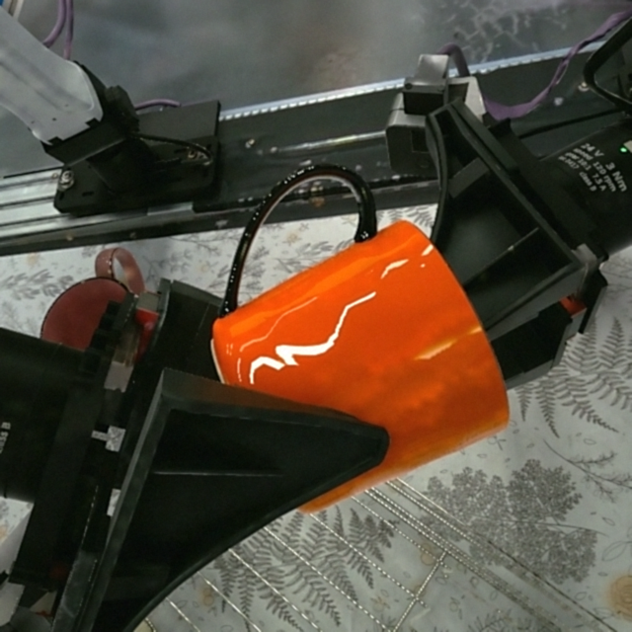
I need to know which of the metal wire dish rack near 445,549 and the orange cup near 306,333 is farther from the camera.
the metal wire dish rack
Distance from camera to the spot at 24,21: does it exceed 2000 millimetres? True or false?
false
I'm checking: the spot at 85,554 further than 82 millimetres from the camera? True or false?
true
